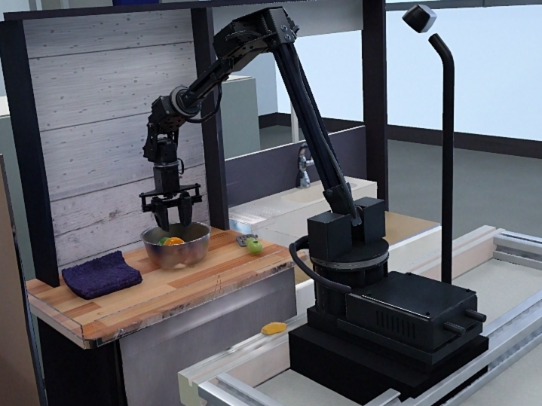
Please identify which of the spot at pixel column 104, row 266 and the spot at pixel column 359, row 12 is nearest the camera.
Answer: the spot at pixel column 104, row 266
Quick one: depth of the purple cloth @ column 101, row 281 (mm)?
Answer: 1000 mm
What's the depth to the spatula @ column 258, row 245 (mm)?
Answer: 1107 mm
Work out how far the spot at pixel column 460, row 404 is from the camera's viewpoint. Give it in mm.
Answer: 756 mm
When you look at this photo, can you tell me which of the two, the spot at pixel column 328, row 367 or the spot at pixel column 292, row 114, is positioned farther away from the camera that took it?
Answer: the spot at pixel column 292, row 114
